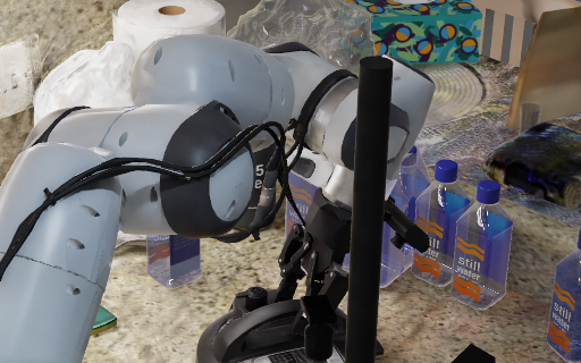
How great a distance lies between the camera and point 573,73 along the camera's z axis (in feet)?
6.650

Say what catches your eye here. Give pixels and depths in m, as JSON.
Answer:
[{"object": "water bottle", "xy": [486, 267], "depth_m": 1.752}]

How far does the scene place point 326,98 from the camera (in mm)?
1449

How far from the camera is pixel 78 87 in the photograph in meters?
1.897

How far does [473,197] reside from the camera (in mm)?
1833

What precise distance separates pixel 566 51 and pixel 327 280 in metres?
0.659

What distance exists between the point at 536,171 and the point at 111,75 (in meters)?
0.626

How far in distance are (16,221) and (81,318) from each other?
0.295ft

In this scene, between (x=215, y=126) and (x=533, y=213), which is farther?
(x=533, y=213)

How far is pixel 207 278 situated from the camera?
1.855 meters

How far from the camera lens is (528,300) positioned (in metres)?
1.822

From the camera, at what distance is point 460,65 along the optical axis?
7.347ft

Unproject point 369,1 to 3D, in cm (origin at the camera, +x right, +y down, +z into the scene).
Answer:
(13.6, -31.1, 225.8)

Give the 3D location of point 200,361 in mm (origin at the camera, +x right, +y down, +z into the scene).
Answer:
(-112, 222, 1616)

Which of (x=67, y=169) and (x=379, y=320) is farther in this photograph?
(x=379, y=320)

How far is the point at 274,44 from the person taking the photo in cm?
209.1

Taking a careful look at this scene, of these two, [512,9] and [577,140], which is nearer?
[577,140]

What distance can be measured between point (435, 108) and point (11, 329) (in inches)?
47.36
